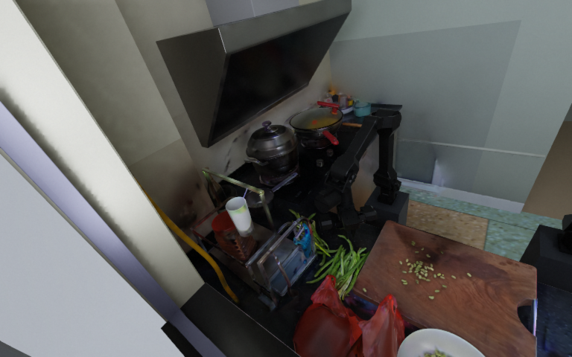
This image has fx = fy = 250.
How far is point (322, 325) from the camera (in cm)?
61.5
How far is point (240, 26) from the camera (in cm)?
77.8
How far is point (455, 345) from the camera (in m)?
0.578
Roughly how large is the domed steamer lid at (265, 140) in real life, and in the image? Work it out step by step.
Physical span ≈ 21.6 cm
Edges: (251, 135), (291, 149)
Span in pixels = √((291 − 251)² + (149 − 135)²) = 42 px
